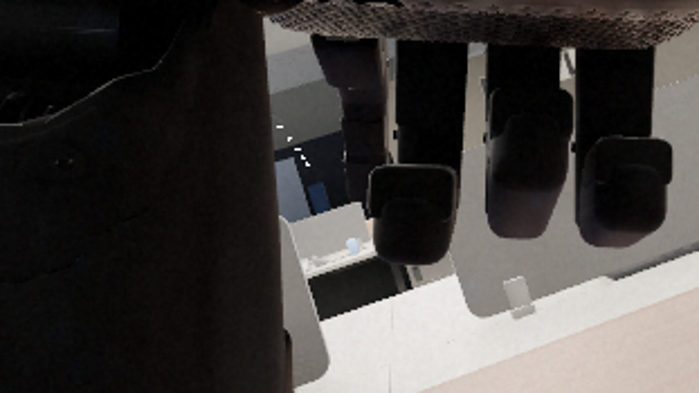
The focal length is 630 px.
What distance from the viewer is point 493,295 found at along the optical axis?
3.605ft

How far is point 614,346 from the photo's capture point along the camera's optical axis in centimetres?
38.9

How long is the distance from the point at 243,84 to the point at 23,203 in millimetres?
21

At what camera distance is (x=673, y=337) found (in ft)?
1.197

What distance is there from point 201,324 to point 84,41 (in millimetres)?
26

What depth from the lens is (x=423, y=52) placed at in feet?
0.432

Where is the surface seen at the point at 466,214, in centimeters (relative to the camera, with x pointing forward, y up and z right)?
(110.2, -2.9, 21.7)

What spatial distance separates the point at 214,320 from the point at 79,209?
0.60 inches

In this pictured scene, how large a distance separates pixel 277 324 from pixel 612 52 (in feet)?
0.293

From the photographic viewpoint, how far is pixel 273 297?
0.071 metres

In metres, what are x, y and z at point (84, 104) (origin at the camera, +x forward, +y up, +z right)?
(0.050, 0.007, -0.019)

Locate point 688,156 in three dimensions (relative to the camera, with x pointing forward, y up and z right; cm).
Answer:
(106.6, 7.3, 63.4)

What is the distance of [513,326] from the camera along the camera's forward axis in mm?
1054

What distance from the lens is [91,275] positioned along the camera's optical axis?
51 mm

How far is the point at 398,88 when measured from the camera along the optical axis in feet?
0.443

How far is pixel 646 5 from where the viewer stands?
5.6cm
